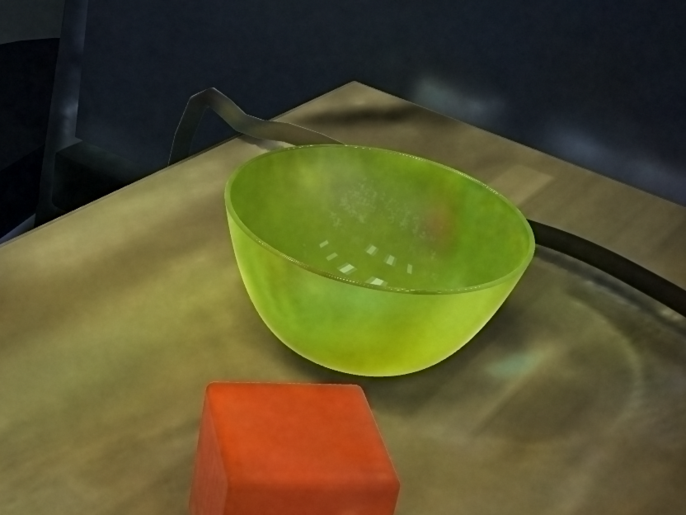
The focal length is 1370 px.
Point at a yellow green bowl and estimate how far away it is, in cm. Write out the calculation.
Location: (371, 296)
Edge pixels: (229, 226), (507, 296)
Size in pixels = √((507 - 229)² + (296 - 226)²) = 287 px
Actual size ≈ 10.6 cm
Distance = focal length × actual size / size in pixels = 1370 × 10.6 / 287 = 50.6 cm
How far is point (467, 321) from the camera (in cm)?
50.7
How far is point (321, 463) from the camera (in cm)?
40.0
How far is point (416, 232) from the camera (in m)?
0.590
